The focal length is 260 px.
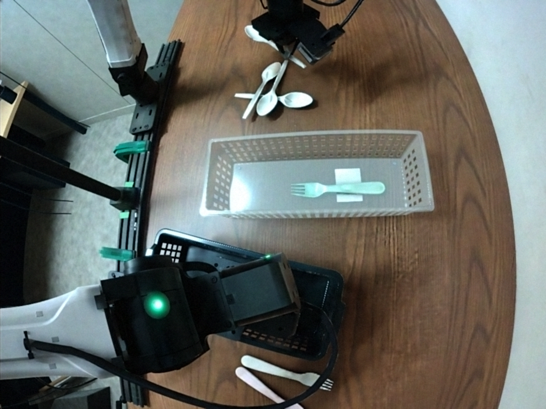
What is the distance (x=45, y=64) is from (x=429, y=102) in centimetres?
177.2

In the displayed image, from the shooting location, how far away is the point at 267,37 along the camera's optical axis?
36.2cm

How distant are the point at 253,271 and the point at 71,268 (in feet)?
6.069

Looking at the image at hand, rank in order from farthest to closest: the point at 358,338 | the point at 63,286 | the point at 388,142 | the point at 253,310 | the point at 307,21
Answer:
the point at 63,286 > the point at 388,142 > the point at 358,338 > the point at 307,21 > the point at 253,310

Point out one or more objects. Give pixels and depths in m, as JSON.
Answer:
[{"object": "clear white plastic basket", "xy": [269, 183], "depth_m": 0.462}, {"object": "light green fork", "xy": [347, 188], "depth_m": 0.424}, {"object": "pale fork", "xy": [307, 377], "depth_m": 0.373}, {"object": "white spoon", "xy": [269, 99], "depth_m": 0.496}]

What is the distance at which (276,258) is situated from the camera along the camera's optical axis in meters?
0.225

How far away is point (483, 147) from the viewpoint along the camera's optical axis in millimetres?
402

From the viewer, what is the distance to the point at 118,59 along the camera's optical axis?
37.0cm

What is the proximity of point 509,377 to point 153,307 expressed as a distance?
2.015 ft

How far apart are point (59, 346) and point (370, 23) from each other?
30.28 inches

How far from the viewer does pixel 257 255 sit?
35.2 cm

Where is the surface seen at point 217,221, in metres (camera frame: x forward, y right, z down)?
(0.468, -0.101, 0.030)

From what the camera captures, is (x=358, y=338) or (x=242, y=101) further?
(x=242, y=101)

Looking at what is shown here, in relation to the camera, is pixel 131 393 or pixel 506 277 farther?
pixel 131 393

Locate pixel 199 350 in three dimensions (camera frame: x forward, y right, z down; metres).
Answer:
(0.163, -0.052, 0.104)

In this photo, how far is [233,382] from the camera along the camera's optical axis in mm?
396

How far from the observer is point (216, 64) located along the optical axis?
560 millimetres

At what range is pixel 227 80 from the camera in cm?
54.0
